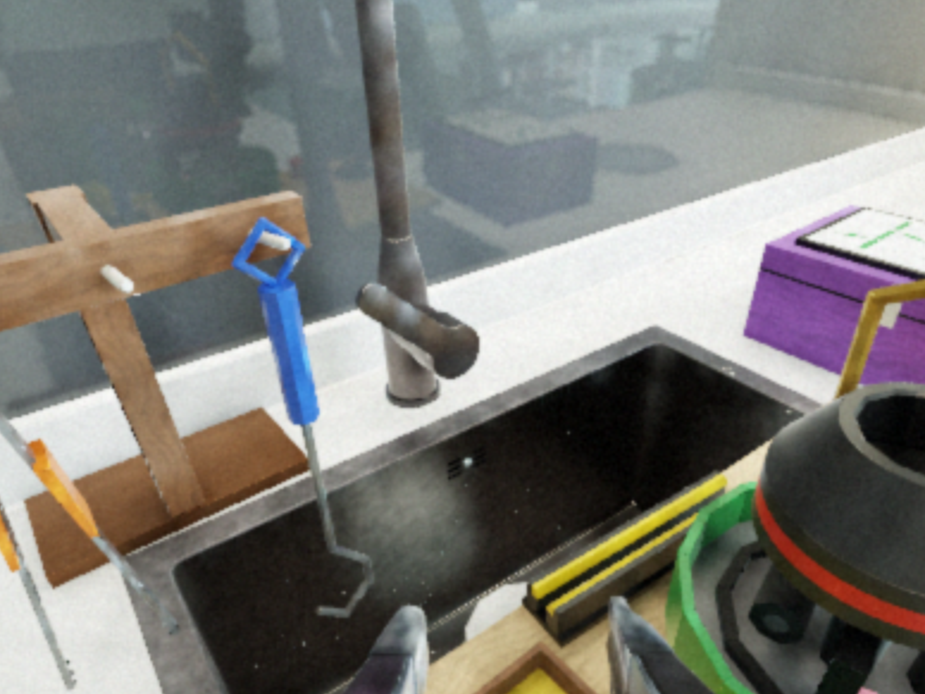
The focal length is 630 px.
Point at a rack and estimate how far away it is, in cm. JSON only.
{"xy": [268, 456], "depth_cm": 46.0}
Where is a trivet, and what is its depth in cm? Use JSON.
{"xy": [840, 685], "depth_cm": 22.0}
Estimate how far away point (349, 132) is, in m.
0.471
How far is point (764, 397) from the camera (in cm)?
52.9
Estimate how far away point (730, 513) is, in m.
0.318
